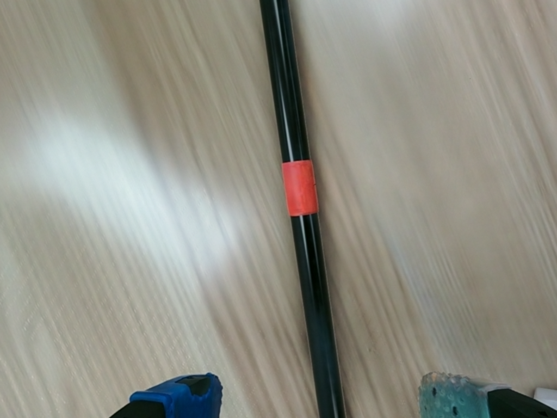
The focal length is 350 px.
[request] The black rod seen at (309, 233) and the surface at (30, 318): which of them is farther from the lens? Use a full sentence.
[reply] From the camera's viewpoint, the farther of the black rod seen at (309, 233) and the surface at (30, 318) is the surface at (30, 318).
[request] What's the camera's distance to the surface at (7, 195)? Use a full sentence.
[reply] From the lens, the surface at (7, 195) is about 16.1 centimetres away.
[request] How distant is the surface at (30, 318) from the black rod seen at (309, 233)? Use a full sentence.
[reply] The black rod seen at (309, 233) and the surface at (30, 318) are 13.7 centimetres apart.
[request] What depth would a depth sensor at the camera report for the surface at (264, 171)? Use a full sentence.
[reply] Relative to the camera, the surface at (264, 171) sits at a depth of 14.8 centimetres.
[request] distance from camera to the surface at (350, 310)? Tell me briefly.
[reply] The surface at (350, 310) sits 14.9 centimetres from the camera.
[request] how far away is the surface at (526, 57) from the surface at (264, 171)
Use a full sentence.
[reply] As the crow flies, the surface at (264, 171) to the surface at (526, 57) is 11.0 centimetres.
